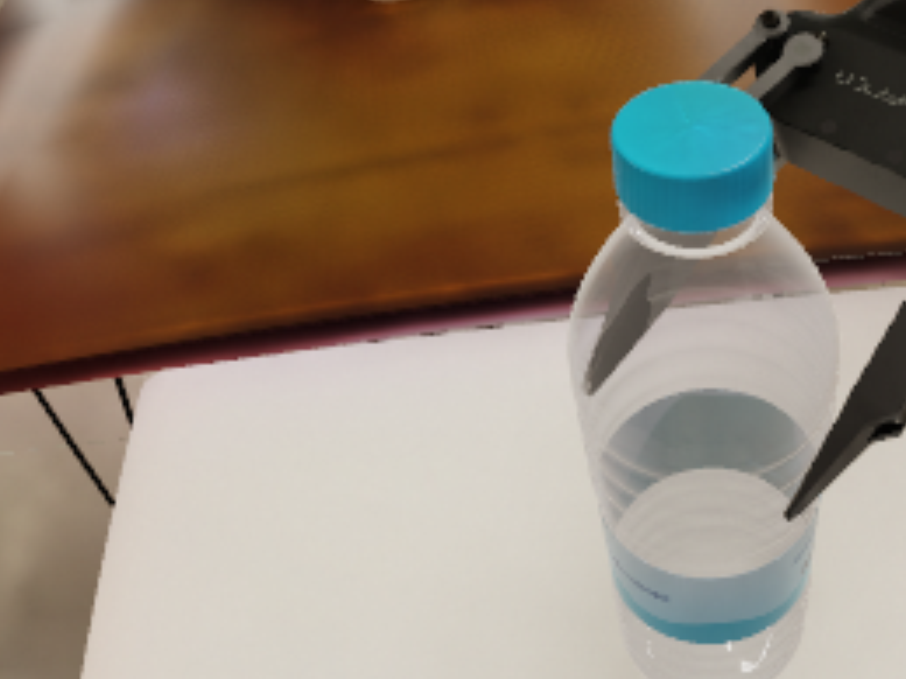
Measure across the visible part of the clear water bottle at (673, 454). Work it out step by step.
Physical span ~ 5.7 cm
Endpoints: (588, 461), (821, 444)
Span in the image = sqrt((821 - 588)**2 + (461 - 444)**2) = 234 px
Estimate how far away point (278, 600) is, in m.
0.580
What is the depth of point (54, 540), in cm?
154.8
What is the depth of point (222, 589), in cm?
59.0
